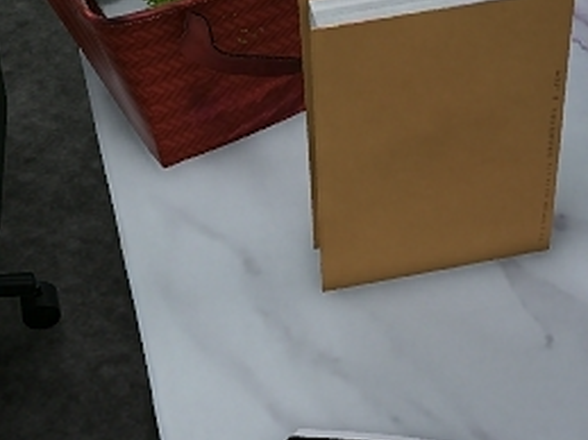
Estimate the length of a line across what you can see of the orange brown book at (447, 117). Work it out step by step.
True span ≈ 17.4 cm
Edges: (309, 141), (565, 98)
Apparent span = √((565 - 309)² + (141 - 98)²) = 260 px
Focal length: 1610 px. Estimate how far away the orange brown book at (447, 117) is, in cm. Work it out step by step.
Depth = focal length · true span / apparent span = 1610 · 17.4 / 260 = 107.7 cm
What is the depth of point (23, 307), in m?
2.065
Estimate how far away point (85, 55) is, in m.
1.413
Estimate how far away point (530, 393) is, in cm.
110.3
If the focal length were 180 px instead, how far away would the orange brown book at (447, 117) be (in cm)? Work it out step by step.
Depth = focal length · true span / apparent span = 180 · 17.4 / 260 = 12.0 cm
